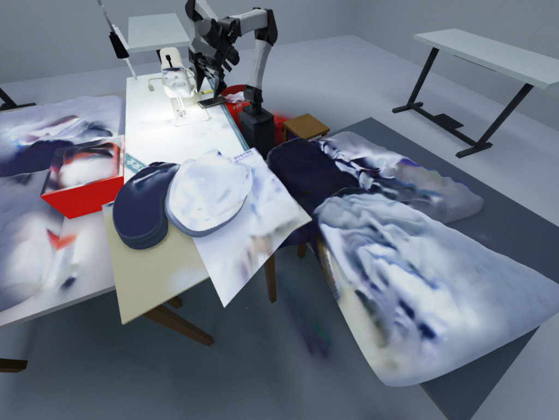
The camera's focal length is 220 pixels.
farther target (the spot at pixel (417,209), the white printed sheet at (236,248)) - The spot at pixel (417,209).
further back: the cream sewing machine at (173,83) or the spot at pixel (185,35) - The spot at pixel (185,35).
depth excess of the spot at pixel (150,40) over the spot at pixel (410,307) - 55.9 inches.
line length the cream sewing machine at (173,83) to the white printed sheet at (236,248) - 34.4 inches.
d_depth(the spot at pixel (269,140), the spot at pixel (408,294)) - 26.1 inches.
the spot at pixel (417,209) → the spot at pixel (150,40) length - 104.9 inches.
point-to-point distance the spot at pixel (269,140)–the spot at pixel (185,35) - 69.9 inches.
